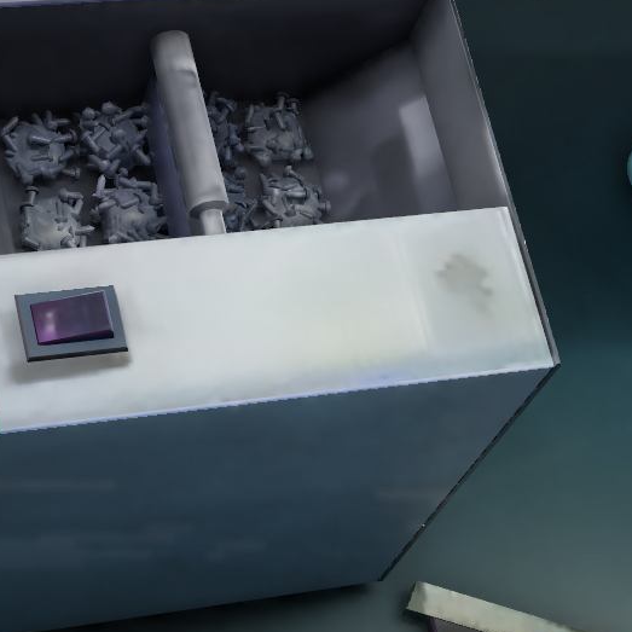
Which is farther from the spot the photo was taken from, the point at (238, 470) or the point at (342, 560)?
the point at (342, 560)
What is the distance between the camera and the point at (463, 422)?
about 507 millimeters
Depth estimate for the point at (405, 85), please.
about 544 millimeters
